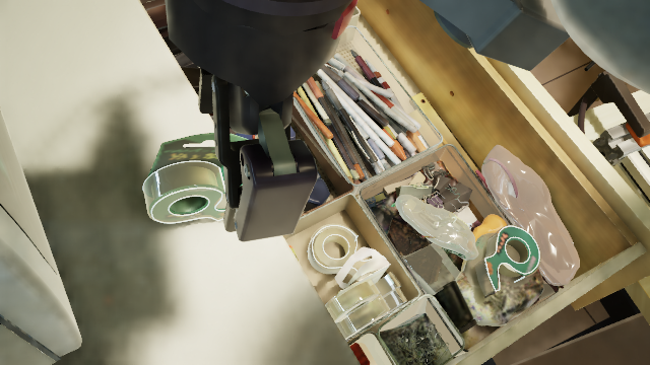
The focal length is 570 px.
(1) What distance is the pink plastic bag seen at 508,175 from the camera at in inches? Leave out the unit.
Solution: 27.3
(2) Is the white pen seen at 322,73 less than 44 in away from where the picture was taken? Reply YES or NO.
Solution: YES
(3) How far is the surface at 352,258 from me, looking through this camera in inches? Leave out the unit.
Solution: 24.9
(4) Looking at this photo, what's the depth of the tape dispenser seen at 529,253 in inches? Leave out the unit.
Solution: 25.9
(5) Estimate depth: the surface at 462,294. (Unit: inches) Leave out the unit.
Solution: 25.9
(6) Between the white pen seen at 322,73 and the pink plastic bag seen at 508,175, what's the distance in inches? Leave out the unit.
Solution: 11.1
